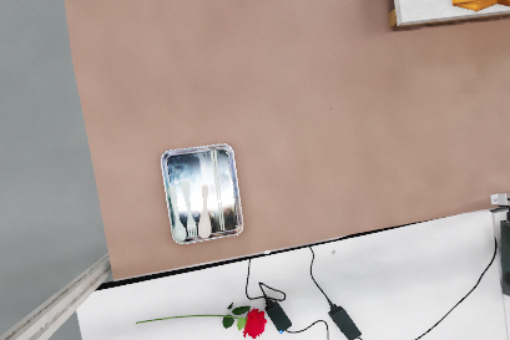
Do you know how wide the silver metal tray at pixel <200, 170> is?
19.7 cm
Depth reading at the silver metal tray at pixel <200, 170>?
83.3 cm
